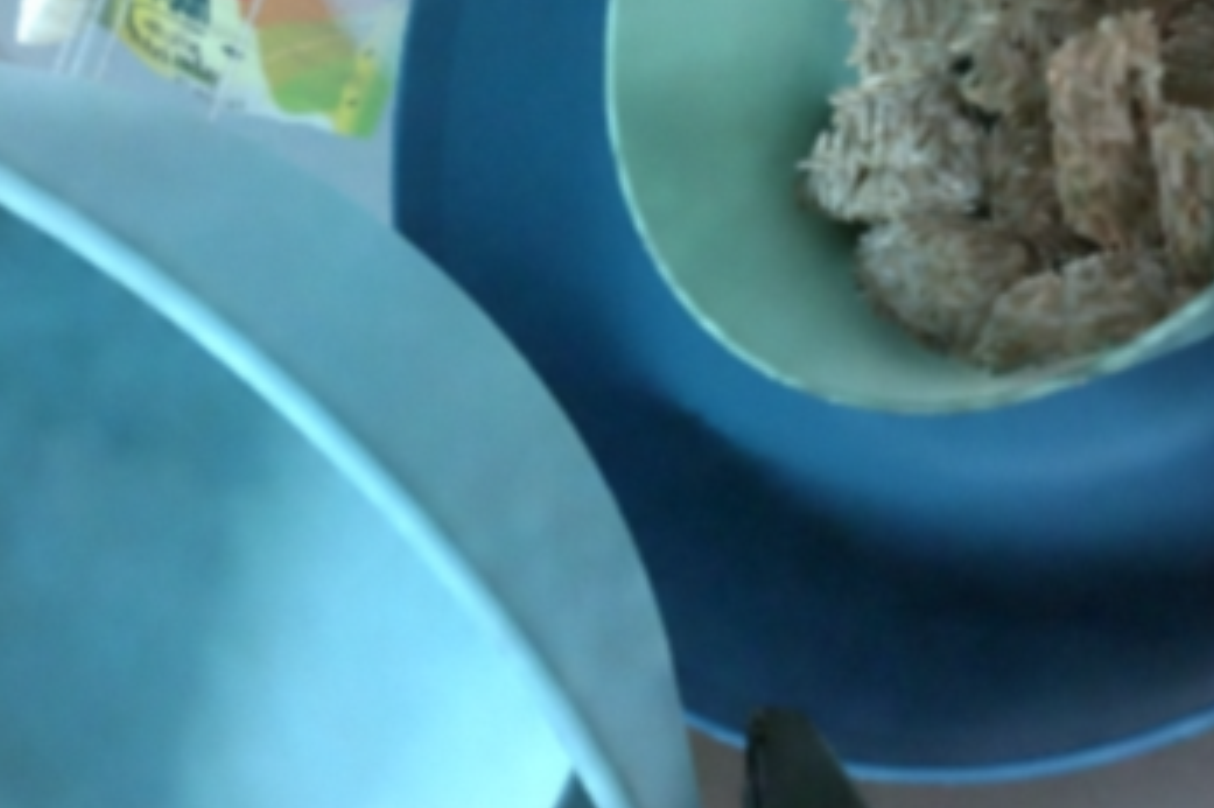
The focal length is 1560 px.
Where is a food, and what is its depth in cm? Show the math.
Pixel: (897, 145)
Endpoints: (798, 168), (982, 135)
Apparent size = √((982 − 798)² + (168 − 135)²) = 187 px
Physical size ≈ 3.0 cm
Distance = focal length × physical size / apparent size = 1560 × 3.0 / 187 = 25.0 cm
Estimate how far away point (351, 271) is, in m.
0.081
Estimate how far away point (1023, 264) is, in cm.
22.8
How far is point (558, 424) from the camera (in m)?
0.097
